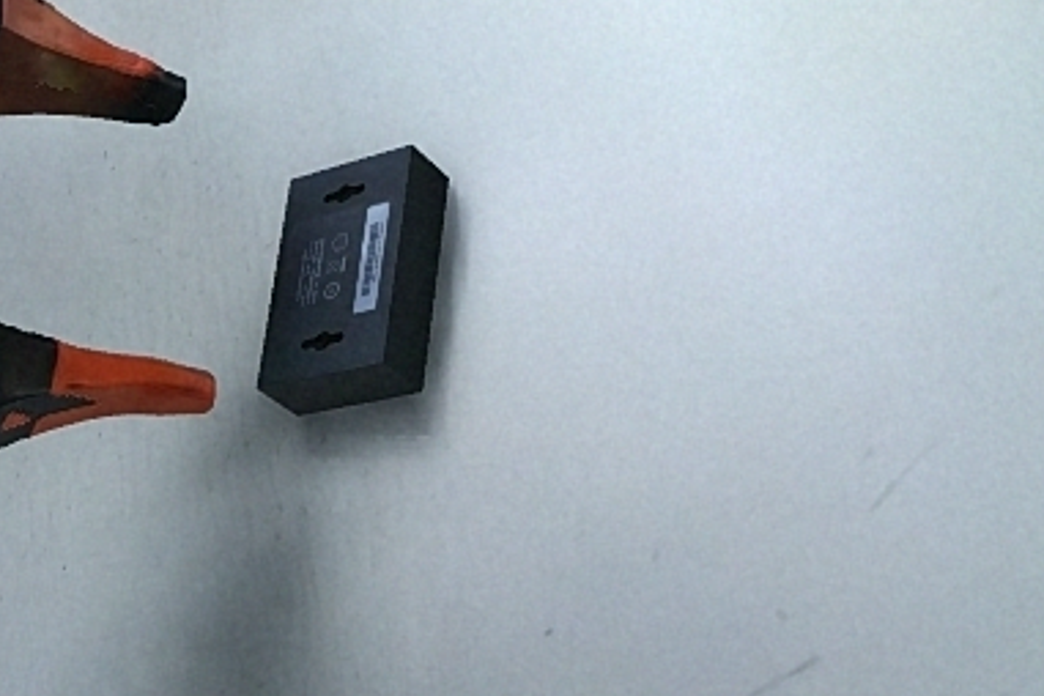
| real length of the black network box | 8.7 cm. |
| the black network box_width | 5.6 cm. |
